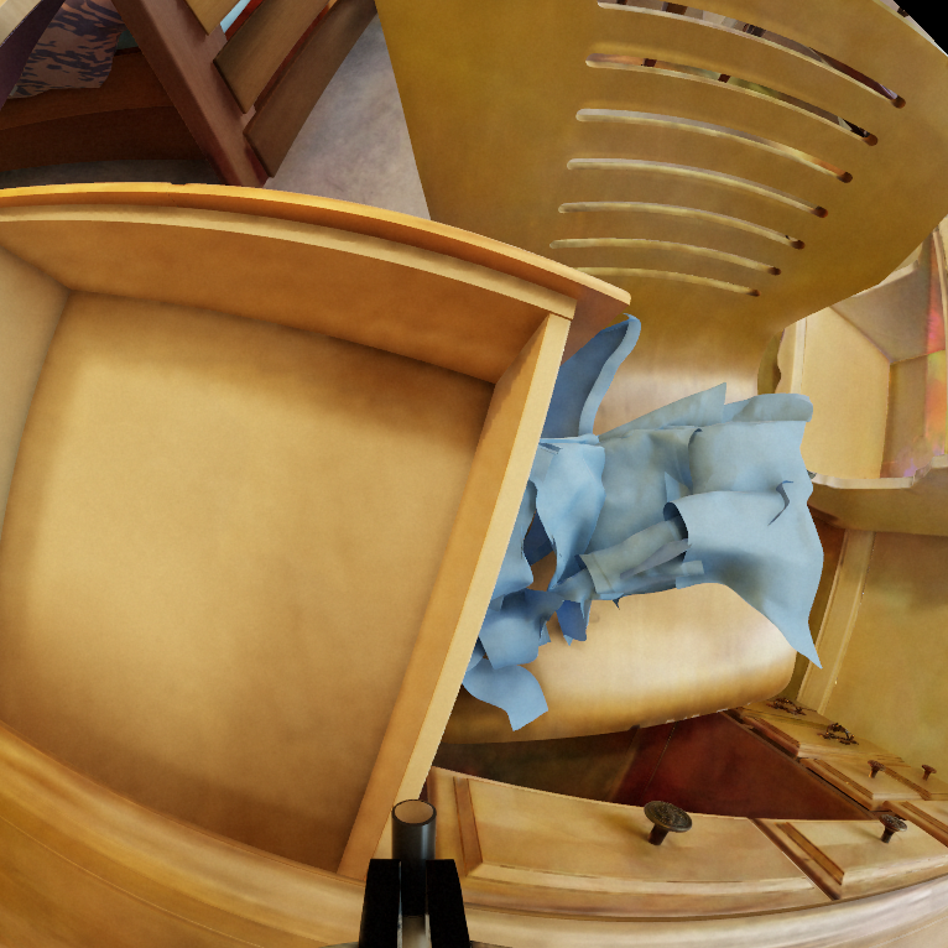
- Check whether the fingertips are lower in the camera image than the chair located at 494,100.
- Yep.
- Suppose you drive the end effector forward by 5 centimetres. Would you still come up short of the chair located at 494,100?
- Yep.
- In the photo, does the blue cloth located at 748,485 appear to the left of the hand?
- Nope.
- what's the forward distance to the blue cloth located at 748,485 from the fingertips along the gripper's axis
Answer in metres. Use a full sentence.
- The fingertips would draw level with the blue cloth located at 748,485 after a forward move of 0.237 metres.
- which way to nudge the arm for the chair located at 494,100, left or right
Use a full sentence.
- The lateral correction needed for the chair located at 494,100 is to the right.
